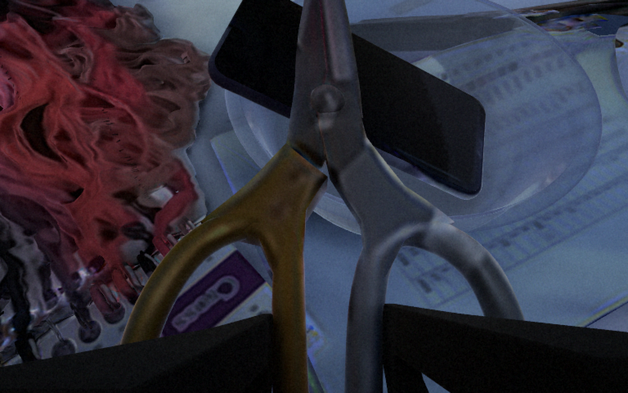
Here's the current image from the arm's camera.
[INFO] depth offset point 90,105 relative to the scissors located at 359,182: 6 inches
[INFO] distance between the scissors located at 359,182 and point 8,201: 8 inches
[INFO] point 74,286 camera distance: 9 inches
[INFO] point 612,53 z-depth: 12 inches
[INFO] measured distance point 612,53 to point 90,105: 14 inches
